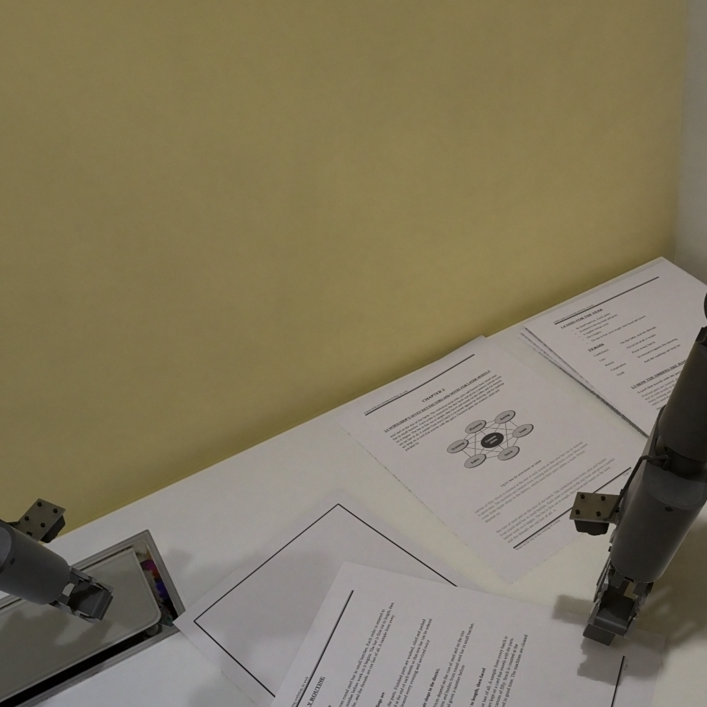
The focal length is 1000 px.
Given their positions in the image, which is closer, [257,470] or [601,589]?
[601,589]

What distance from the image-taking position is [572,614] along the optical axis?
855mm

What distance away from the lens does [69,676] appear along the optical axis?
1018 millimetres

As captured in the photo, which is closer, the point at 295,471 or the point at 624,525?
the point at 624,525

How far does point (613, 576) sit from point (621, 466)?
0.263 m

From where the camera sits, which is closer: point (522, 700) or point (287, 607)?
point (522, 700)

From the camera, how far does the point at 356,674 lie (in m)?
0.846

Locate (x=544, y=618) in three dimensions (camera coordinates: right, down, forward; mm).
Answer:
(165, 229, 857)

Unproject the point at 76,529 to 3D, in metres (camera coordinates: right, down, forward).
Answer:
(-0.288, 0.183, 1.042)

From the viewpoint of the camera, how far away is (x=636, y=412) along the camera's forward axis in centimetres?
102.3

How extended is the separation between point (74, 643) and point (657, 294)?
0.743 meters

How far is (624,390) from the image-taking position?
105.1 cm

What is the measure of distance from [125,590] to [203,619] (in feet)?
0.309

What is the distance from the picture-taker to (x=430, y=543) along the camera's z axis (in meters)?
0.946

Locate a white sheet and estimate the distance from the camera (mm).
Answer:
[255,645], 889 mm

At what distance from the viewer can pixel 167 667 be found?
0.889 metres

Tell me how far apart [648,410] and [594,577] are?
0.218 metres

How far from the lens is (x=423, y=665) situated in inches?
33.15
